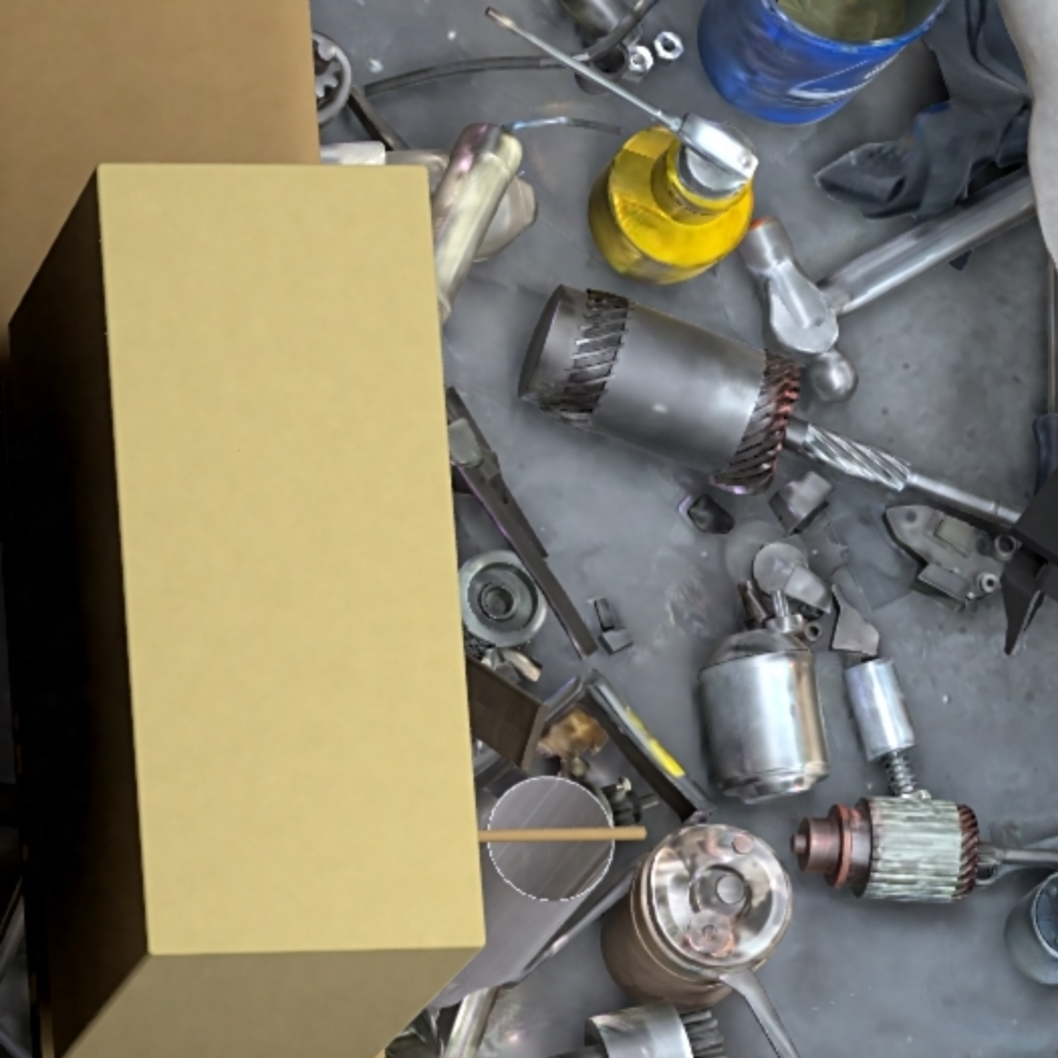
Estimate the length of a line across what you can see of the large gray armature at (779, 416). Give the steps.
Real span ≈ 7.3 cm
Opposite edges: (748, 495), (799, 367)
Span in pixels = sqrt((799 - 748)^2 + (495 - 367)^2) = 138 px
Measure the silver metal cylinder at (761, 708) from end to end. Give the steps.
Real span ≈ 12.3 cm
Opposite edges: (744, 580), (775, 801)
Span in pixels = sqrt((775 - 744)^2 + (801 - 580)^2) = 223 px
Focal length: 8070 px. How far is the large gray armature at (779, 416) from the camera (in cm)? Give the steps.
Distance = focal length * real span / span in pixels = 8070 * 7.3 / 138 = 426.9 cm
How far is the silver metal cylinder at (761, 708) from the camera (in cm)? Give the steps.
Distance = focal length * real span / span in pixels = 8070 * 12.3 / 223 = 445.1 cm
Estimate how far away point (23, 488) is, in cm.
353.7
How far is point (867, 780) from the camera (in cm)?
425.9
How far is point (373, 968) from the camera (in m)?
3.347
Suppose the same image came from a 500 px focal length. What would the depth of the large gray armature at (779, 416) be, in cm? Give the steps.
Distance = focal length * real span / span in pixels = 500 * 7.3 / 138 = 26.4 cm
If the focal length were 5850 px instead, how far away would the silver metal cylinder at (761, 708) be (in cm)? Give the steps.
Distance = focal length * real span / span in pixels = 5850 * 12.3 / 223 = 322.7 cm
